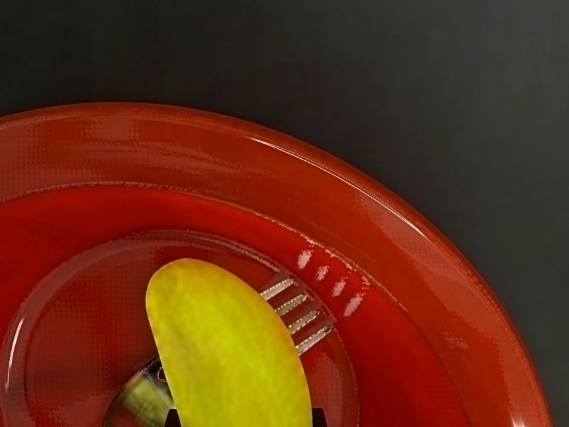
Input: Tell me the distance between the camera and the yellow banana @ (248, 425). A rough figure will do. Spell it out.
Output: Fourteen centimetres
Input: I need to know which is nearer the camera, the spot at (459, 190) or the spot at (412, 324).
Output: The spot at (412, 324)
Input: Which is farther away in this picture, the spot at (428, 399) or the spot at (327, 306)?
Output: The spot at (327, 306)
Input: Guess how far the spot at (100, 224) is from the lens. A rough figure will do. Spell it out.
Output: Seventeen centimetres
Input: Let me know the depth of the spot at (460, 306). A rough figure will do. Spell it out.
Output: Thirteen centimetres
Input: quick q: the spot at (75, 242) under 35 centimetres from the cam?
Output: Yes
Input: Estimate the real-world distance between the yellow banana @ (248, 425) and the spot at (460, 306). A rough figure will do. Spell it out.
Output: Five centimetres
